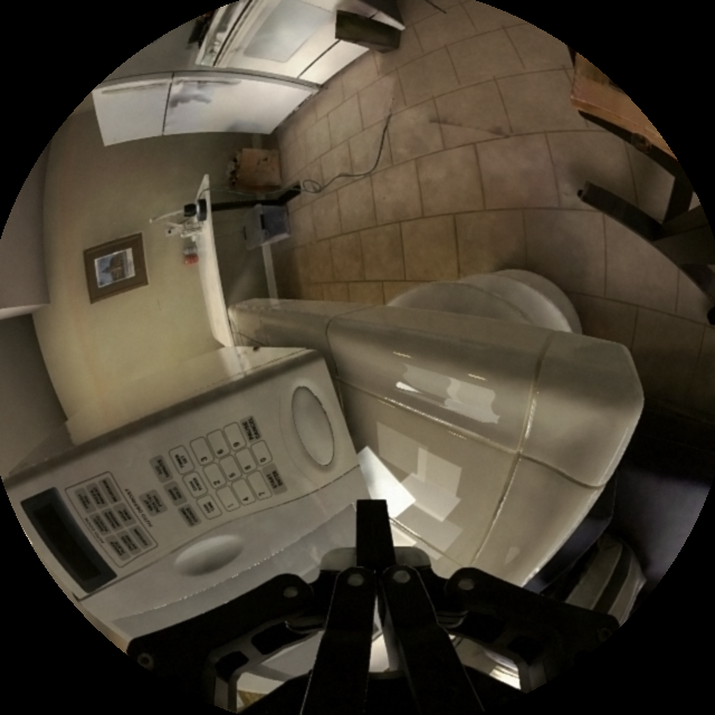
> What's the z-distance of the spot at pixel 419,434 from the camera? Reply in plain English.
It's 16.6 centimetres away.
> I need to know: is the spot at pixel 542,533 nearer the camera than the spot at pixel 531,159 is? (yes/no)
Yes.
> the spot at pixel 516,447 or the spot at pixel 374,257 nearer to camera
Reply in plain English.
Closer: the spot at pixel 516,447
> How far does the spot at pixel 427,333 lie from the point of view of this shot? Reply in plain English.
Somewhere near 14.2 centimetres.
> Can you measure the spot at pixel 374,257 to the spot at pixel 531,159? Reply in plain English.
Somewhere around 94.8 centimetres.
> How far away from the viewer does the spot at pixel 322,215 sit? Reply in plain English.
It's roughly 156.2 centimetres from the lens.
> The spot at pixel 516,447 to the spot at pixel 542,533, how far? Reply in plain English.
About 6.4 centimetres, straight-line.
